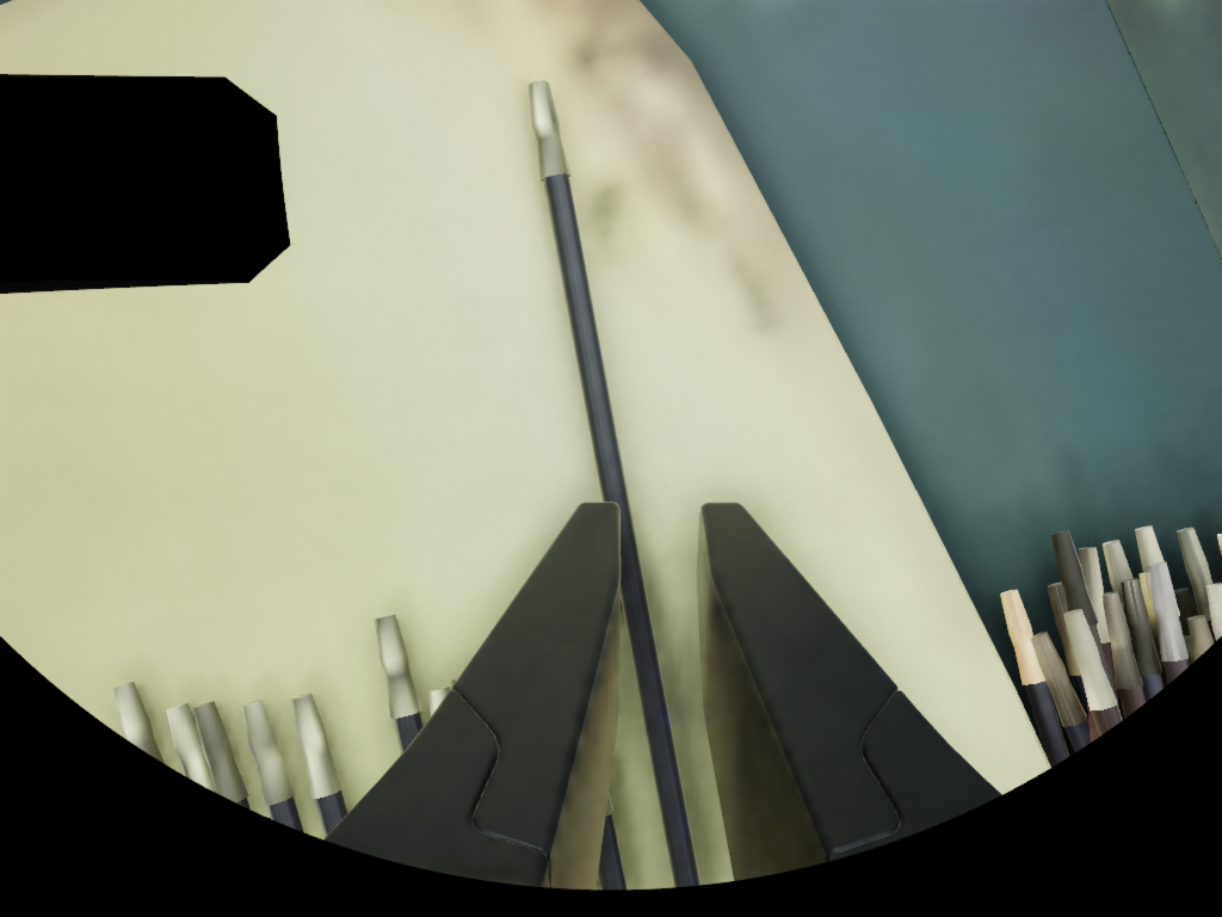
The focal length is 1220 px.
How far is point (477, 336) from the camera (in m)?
0.132
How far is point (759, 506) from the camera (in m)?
0.134
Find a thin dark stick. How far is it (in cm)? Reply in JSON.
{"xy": [610, 453], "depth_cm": 13.0}
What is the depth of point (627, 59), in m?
0.135
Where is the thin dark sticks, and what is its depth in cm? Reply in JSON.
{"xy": [1114, 641], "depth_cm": 13.5}
